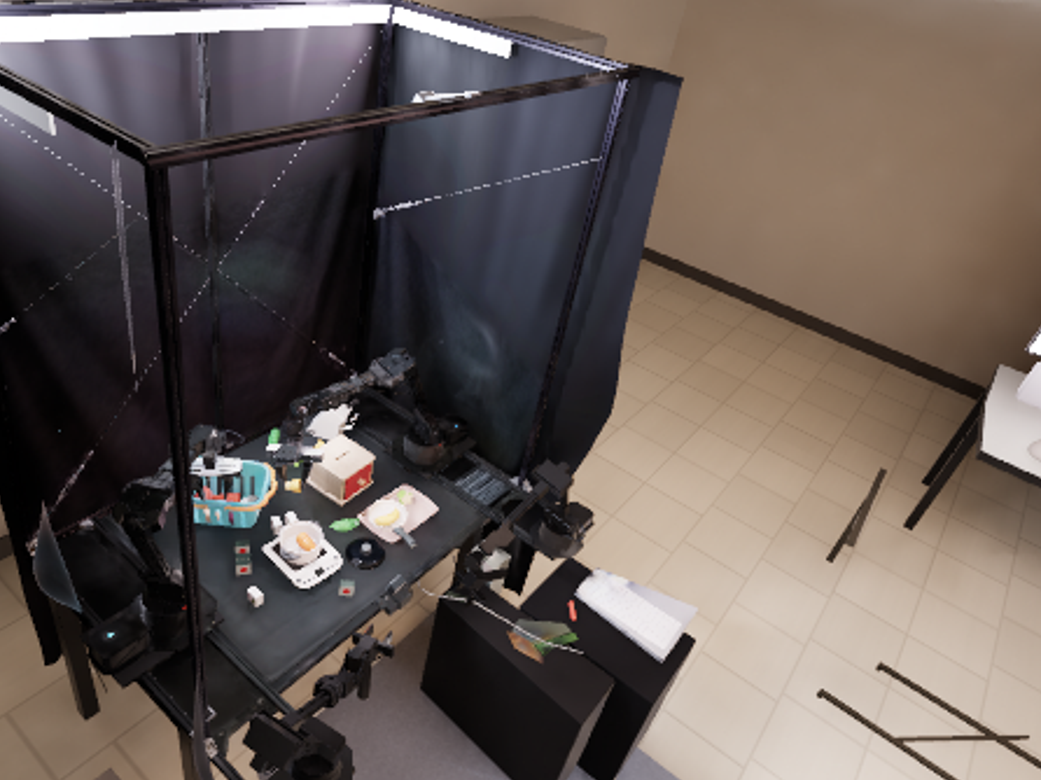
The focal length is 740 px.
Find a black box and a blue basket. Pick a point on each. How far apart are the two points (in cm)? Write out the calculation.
Black box: at (547, 741), depth ≈ 217.5 cm
Blue basket: at (260, 472), depth ≈ 214.6 cm
Gap in the image plane ≈ 115.0 cm
Depth gap = 217.5 - 214.6 = 2.9 cm
Total distance = √(gap in the image plane² + depth gap²) = √(115.0² + 2.9²) = 115.0 cm
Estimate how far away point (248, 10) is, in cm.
167.7
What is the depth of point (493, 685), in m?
2.27
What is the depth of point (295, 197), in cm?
209.6
